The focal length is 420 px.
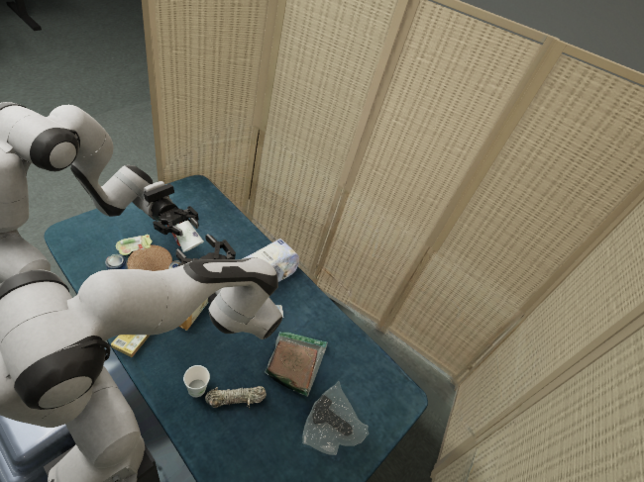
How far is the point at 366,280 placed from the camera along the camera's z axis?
2.293m

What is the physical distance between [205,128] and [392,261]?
3.606 ft

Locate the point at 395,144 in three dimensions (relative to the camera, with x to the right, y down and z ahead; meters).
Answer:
(0.307, -0.405, 1.726)

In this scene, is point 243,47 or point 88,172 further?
point 243,47

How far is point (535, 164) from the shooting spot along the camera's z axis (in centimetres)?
147.6

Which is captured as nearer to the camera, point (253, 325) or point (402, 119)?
point (253, 325)

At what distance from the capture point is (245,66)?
5.582ft

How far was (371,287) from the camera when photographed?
230.5 cm

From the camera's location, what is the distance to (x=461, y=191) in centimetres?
169.5

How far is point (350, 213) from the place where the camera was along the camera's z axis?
2.069 m

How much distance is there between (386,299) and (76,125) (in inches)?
67.47

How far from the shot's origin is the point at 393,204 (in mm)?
1906

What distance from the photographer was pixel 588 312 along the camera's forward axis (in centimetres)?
131.9

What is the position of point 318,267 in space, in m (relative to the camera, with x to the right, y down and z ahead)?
(-0.020, 0.154, 2.432)

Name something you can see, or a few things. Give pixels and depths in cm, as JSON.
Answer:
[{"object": "reddish-brown block", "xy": [292, 354], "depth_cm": 140.2}, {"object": "green lip balm pack", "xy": [125, 245], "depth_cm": 157.9}, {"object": "clear plastic bag", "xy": [325, 433], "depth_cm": 126.0}]

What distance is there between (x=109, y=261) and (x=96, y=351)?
88.7 centimetres

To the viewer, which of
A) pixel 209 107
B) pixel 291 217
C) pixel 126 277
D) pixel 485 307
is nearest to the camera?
pixel 126 277

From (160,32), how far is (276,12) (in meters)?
0.459
